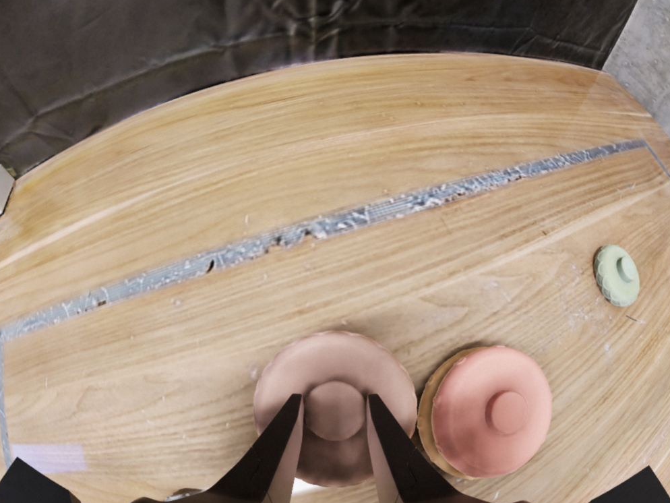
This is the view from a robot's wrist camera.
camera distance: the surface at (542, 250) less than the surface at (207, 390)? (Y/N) N
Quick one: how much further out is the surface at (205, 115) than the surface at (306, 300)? 102 millimetres
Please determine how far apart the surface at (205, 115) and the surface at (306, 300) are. 259 millimetres
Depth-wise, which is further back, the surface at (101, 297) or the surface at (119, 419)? the surface at (101, 297)
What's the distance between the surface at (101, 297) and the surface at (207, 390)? 135 millimetres
